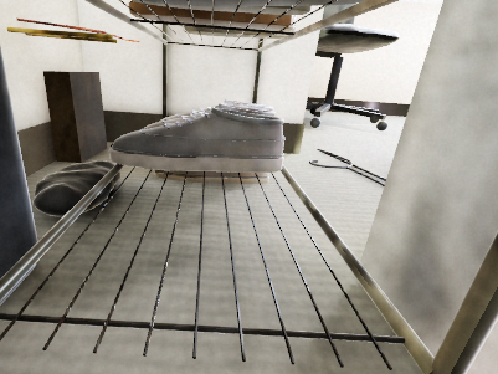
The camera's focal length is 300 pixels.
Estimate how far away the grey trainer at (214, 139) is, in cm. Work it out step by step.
True size ≈ 25.4 cm
Endpoints: (118, 138), (283, 141)
Size in the image = √((283 - 118)² + (141 - 138)²) = 165 px
Depth = focal length · true size / size in the image = 300 · 25.4 / 165 = 46.2 cm
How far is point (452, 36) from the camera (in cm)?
26.5
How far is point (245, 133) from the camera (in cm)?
45.1
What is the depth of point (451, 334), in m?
0.164
